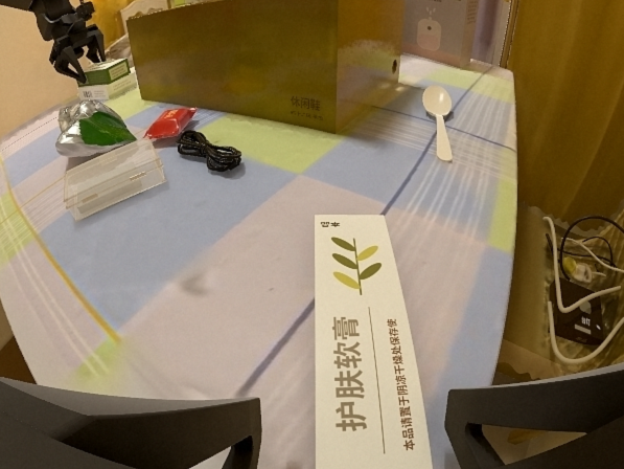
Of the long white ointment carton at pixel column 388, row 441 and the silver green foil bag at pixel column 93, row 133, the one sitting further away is the silver green foil bag.
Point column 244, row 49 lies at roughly 28.2 centimetres from the camera.
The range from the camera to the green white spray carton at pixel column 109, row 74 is 42.0 centimetres.
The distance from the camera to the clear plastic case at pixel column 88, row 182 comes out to 20.2 centimetres.
